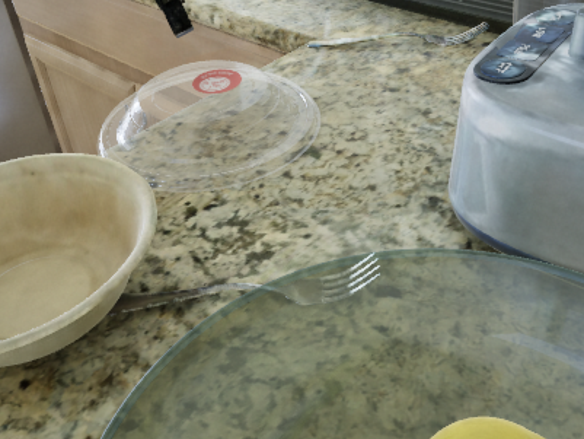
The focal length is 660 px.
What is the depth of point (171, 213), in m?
0.554
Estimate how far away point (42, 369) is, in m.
0.433
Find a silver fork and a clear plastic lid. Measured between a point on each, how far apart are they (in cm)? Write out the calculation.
Silver fork: at (140, 301), depth ~ 46.8 cm
Clear plastic lid: at (255, 133), depth ~ 60.0 cm
Gap in the image plane ~ 15.3 cm
Depth gap = 60.0 - 46.8 = 13.2 cm
Distance = sqrt(gap in the image plane**2 + depth gap**2) = sqrt(15.3**2 + 13.2**2) = 20.2 cm
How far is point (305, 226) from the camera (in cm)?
52.7
